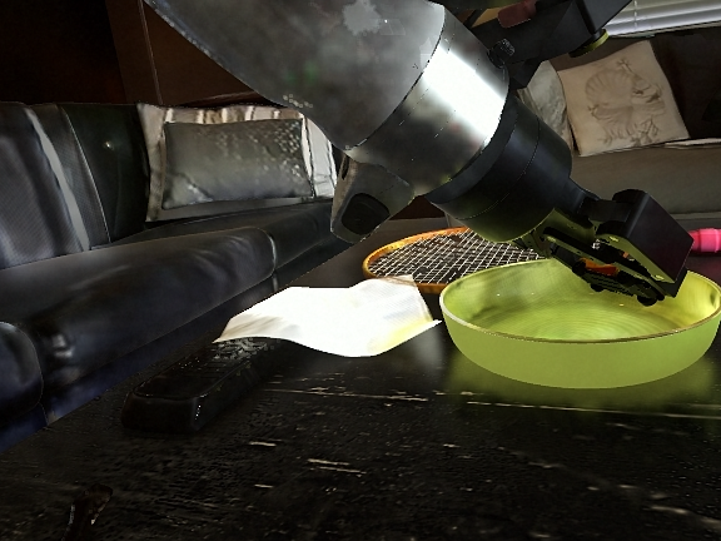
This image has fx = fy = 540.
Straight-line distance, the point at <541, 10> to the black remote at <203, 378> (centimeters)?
29 centimeters.
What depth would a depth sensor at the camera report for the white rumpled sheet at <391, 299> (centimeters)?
49 centimeters.
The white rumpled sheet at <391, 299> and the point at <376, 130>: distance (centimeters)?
25 centimeters.
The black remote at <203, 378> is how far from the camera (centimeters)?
34 centimeters.
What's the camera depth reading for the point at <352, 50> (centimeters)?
23 centimeters.
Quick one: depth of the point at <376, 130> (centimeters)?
25 centimeters.
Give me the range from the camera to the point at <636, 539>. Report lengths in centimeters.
19 centimeters.
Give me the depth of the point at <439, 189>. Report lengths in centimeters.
30 centimeters.
